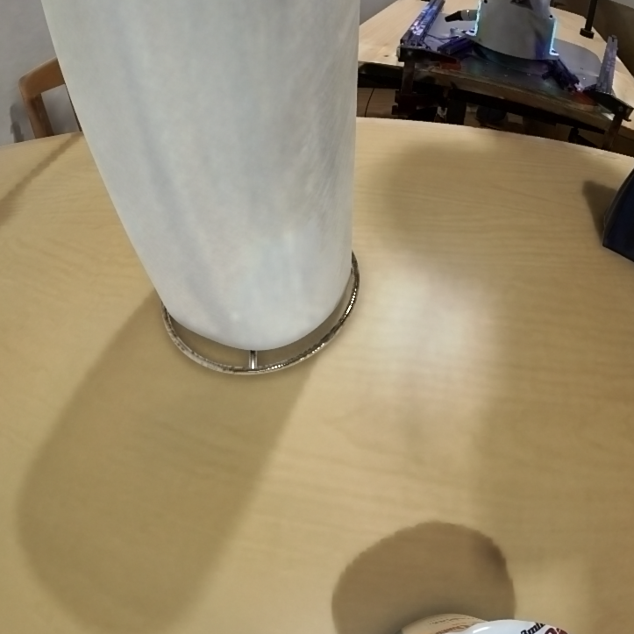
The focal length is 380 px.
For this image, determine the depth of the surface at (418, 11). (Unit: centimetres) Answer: 79.8 cm
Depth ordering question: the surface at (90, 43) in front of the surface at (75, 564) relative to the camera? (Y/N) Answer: Y
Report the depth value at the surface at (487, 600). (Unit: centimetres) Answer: 16.0 cm
